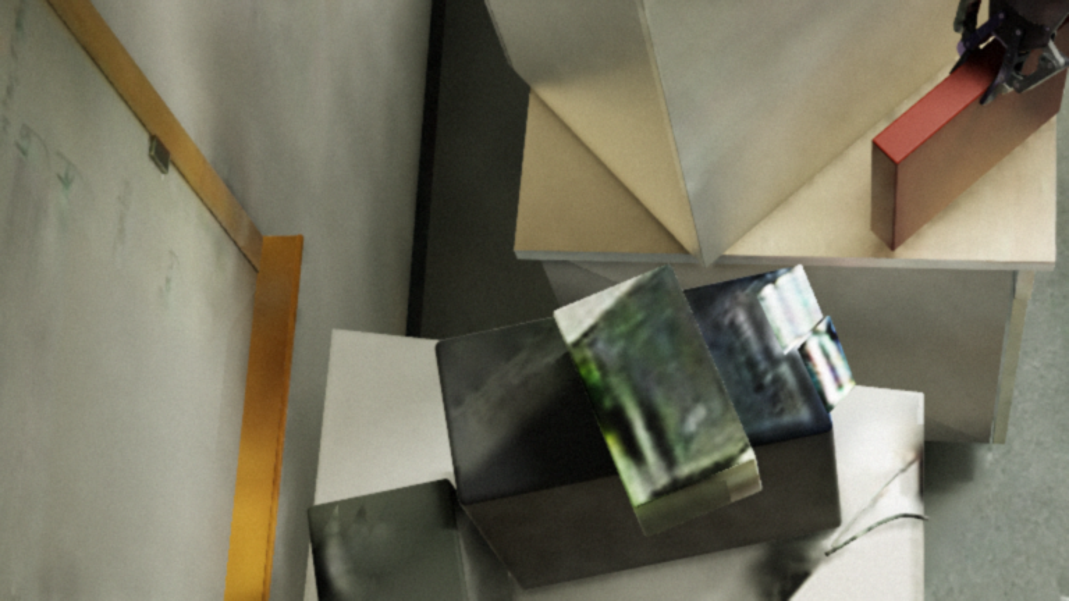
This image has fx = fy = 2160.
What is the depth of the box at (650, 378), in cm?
218.6
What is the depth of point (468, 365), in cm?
231.1
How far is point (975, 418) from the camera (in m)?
3.13
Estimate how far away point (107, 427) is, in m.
2.12
